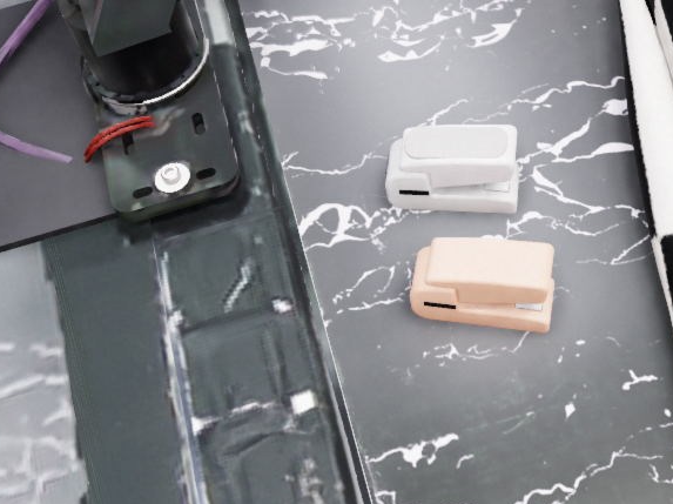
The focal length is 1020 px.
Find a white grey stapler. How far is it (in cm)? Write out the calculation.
Pixel: (456, 172)
Endpoints: (385, 169), (519, 169)
Apparent size = 519 - 385 = 134 px
Actual size: about 6.9 cm
Depth = focal length * actual size / apparent size = 1020 * 6.9 / 134 = 52.5 cm
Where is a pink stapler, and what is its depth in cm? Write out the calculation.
Pixel: (462, 270)
Endpoints: (412, 272), (554, 289)
Apparent size = sqrt((554 - 412)^2 + (289 - 272)^2) = 143 px
Actual size: about 6.8 cm
Depth = focal length * actual size / apparent size = 1020 * 6.8 / 143 = 48.5 cm
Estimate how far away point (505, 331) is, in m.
0.49
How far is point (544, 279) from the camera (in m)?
0.45
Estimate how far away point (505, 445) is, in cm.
46.0
